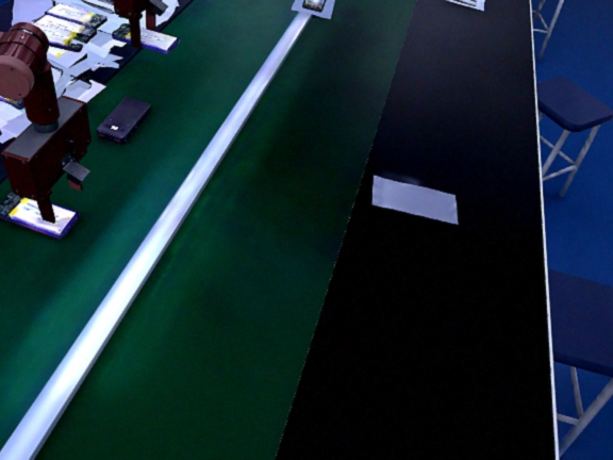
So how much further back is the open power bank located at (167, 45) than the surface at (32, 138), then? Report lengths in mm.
404
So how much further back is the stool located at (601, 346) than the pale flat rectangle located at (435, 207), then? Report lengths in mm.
179
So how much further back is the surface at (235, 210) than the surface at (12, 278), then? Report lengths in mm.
198
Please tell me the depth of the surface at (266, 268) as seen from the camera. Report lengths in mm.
981
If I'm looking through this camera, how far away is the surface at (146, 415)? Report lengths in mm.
761
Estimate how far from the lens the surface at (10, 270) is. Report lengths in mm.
875
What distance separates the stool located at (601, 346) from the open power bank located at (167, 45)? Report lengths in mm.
1257
